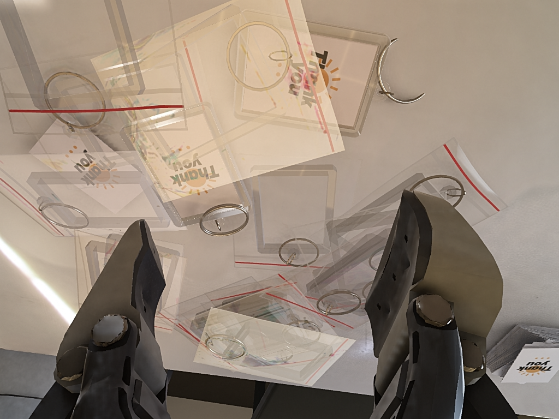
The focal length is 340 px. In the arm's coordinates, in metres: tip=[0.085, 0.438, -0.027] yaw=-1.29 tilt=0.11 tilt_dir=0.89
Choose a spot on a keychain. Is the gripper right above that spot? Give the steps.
Keychain: at (340, 34)
Going straight down, the gripper lands at: (273, 168)
Error right in the picture ≈ 0.029 m
Error up in the picture ≈ 0.052 m
Picture right, in the arm's axes = (cos(yaw), sin(yaw)) = (cos(-1.29), sin(-1.29)) = (0.277, -0.961)
Picture up, in the arm's axes = (-sin(yaw), cos(yaw)) = (0.961, 0.277)
Move = error right · picture right + error up · picture up = 0.029 · (0.277, -0.961) + 0.052 · (0.961, 0.277) = (0.058, -0.013) m
Goal = tip + move = (0.085, 0.438) + (0.058, -0.013) = (0.143, 0.425) m
Distance to move = √(0.058² + (-0.013)²) = 0.059 m
Lined up (within 0.02 m)? 0.059 ≥ 0.02, so no
